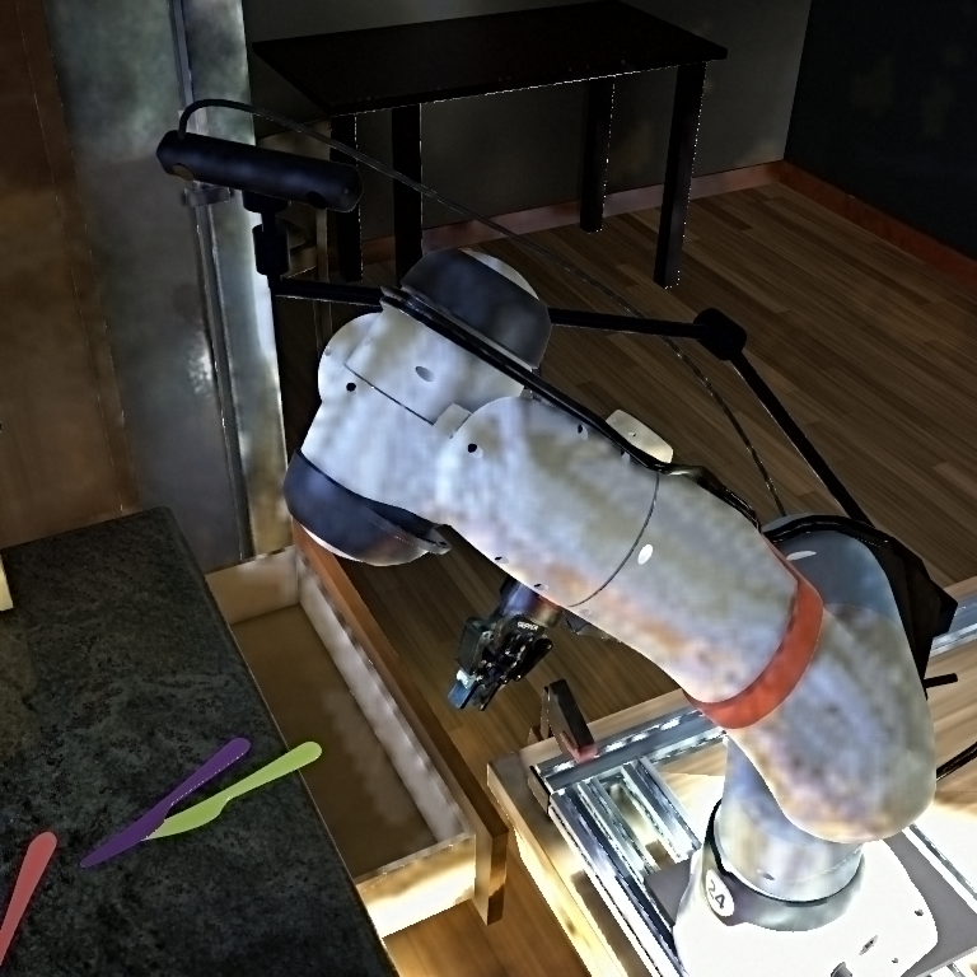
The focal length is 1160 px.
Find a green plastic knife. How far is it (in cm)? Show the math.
Pixel: (290, 762)
Edge pixels: (154, 838), (320, 747)
Size in the image = sqrt((320 - 154)^2 + (838 - 747)^2) = 189 px
Real size: about 15.9 cm
Distance from the camera = focal length * real size / size in the image = 1160 * 15.9 / 189 = 97.6 cm
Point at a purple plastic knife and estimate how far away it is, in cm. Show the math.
Pixel: (146, 827)
Edge pixels: (95, 863), (248, 741)
Size in the image = sqrt((248 - 95)^2 + (863 - 741)^2) = 196 px
Real size: about 16.3 cm
Distance from the camera = focal length * real size / size in the image = 1160 * 16.3 / 196 = 96.5 cm
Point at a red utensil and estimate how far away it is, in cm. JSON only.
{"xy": [34, 852], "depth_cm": 95.6}
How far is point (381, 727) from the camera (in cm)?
128.0
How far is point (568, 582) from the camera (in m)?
0.688
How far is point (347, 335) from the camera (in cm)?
83.7
